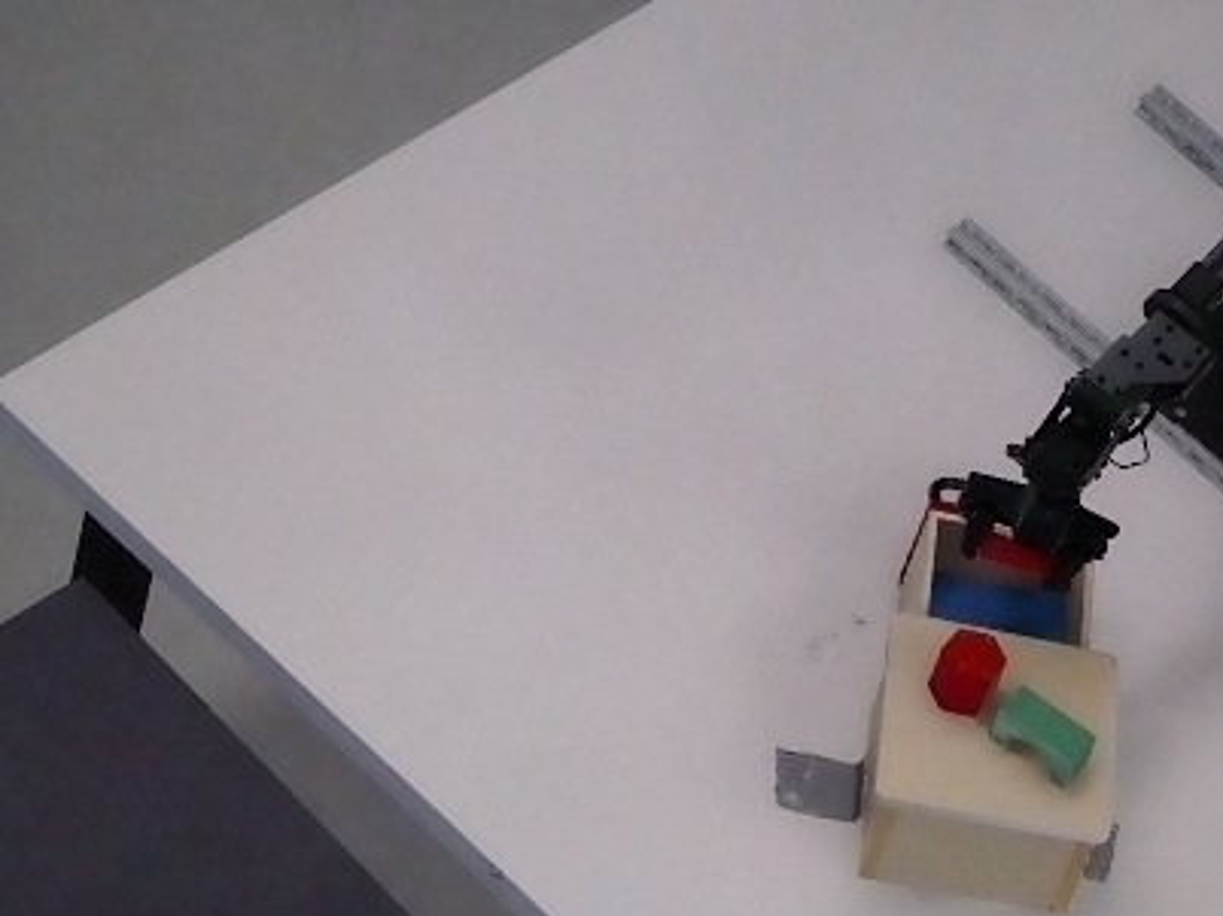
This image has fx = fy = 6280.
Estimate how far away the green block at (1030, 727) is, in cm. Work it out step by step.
Actual size ~ 6.5 cm
Edge pixels: (1001, 706), (1084, 766)
Size in the image = sqrt((1084 - 1001)**2 + (766 - 706)**2) = 102 px
Depth = focal length * actual size / size in the image = 6280 * 6.5 / 102 = 400.2 cm
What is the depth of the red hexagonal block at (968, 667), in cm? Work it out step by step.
Actual size ~ 5.4 cm
Edge pixels: (951, 711), (983, 633)
Size in the image = sqrt((983 - 951)**2 + (711 - 633)**2) = 84 px
Depth = focal length * actual size / size in the image = 6280 * 5.4 / 84 = 403.7 cm
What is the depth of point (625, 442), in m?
4.221
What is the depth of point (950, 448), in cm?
427.8
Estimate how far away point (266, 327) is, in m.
4.214
